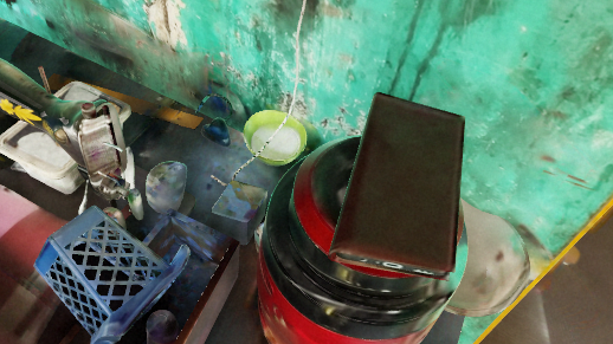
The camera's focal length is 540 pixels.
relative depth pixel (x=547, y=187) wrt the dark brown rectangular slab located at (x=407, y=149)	197 millimeters
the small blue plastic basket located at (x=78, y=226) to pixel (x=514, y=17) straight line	482 millimeters
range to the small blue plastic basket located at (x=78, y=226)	520 millimeters
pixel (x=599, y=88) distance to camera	565 millimeters
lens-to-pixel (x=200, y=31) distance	791 millimeters
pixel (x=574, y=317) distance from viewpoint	1052 millimeters
